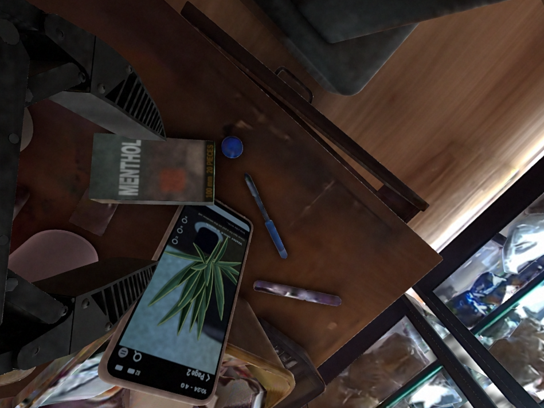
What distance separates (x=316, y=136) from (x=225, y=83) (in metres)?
0.187

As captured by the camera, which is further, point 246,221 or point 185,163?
point 246,221

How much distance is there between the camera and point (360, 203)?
32.3 cm

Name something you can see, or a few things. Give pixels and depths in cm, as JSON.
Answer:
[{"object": "blue disc", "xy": [228, 144], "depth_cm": 26.1}, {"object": "blue pen", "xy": [283, 252], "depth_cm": 32.4}, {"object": "smartphone", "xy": [196, 275], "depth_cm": 23.1}, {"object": "menthol cigarette pack", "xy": [177, 167], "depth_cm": 23.8}]

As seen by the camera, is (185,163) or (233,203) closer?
(185,163)

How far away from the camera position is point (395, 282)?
1.275 ft

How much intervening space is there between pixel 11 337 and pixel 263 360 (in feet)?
0.658

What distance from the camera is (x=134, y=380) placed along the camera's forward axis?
0.170 m

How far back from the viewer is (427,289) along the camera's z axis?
3.827ft

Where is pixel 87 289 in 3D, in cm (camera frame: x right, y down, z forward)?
(-7.5, 3.5, 11.6)

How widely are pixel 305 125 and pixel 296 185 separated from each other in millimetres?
132

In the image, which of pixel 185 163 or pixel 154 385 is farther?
pixel 185 163

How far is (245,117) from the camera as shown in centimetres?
26.2

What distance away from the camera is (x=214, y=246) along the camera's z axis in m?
0.257

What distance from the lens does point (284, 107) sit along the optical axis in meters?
0.378

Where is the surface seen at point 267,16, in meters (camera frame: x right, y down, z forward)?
(-0.009, -0.462, 0.694)

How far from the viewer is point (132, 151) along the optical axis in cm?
23.3

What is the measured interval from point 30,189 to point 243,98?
21.0 centimetres
